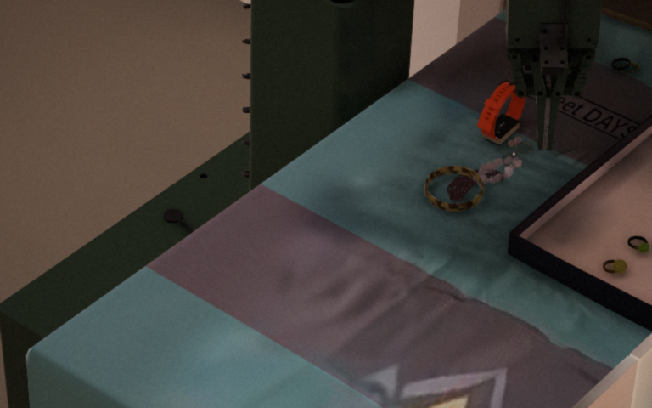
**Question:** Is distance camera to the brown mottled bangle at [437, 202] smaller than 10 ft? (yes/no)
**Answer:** Yes.

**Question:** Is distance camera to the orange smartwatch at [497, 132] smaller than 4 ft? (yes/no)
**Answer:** No.

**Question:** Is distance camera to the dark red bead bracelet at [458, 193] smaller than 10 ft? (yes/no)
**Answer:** Yes.

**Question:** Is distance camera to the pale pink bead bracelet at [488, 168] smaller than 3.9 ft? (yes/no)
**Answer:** No.

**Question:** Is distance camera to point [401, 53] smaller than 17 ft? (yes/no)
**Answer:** Yes.

